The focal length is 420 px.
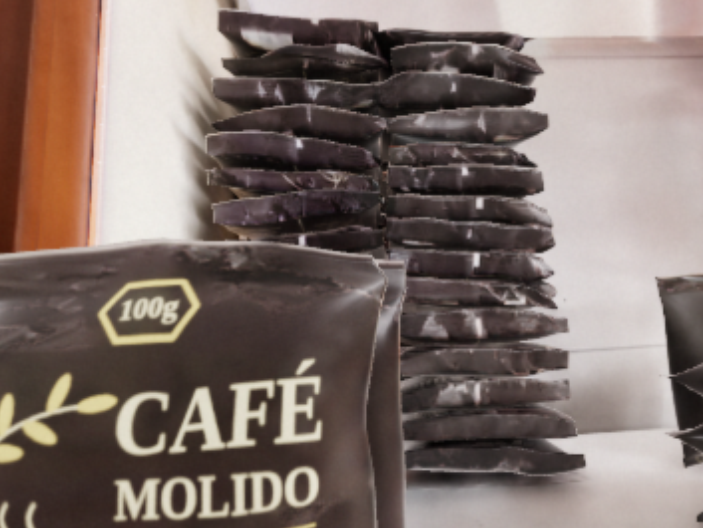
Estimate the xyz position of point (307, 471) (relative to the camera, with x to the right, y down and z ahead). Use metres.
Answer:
(-0.009, 0.049, 0.099)

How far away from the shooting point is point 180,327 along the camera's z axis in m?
0.11

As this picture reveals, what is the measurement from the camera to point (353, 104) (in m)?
0.29

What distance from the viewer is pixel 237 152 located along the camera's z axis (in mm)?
280

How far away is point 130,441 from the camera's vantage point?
101 mm

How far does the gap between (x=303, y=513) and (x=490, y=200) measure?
0.740 ft

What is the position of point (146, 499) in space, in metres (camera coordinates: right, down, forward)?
(-0.045, 0.052, 0.097)

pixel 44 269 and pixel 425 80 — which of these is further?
pixel 425 80

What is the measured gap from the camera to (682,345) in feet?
0.84

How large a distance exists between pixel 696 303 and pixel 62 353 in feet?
1.14

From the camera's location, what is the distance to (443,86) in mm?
282

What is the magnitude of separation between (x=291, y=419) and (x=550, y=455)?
20.5cm

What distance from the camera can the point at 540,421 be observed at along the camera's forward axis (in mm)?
244

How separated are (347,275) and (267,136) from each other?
0.644ft

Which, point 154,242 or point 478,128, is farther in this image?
point 478,128

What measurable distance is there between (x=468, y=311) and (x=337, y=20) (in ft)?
0.71

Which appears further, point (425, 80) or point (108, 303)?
point (425, 80)

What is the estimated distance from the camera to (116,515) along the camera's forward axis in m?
0.10

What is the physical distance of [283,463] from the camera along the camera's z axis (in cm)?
9.8

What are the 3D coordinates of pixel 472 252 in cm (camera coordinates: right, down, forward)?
(8.1, -0.8, 26.3)

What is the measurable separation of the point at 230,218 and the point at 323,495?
21.0cm

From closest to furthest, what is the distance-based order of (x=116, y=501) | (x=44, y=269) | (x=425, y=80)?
(x=116, y=501) < (x=44, y=269) < (x=425, y=80)

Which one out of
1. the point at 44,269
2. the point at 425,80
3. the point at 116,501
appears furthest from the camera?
the point at 425,80
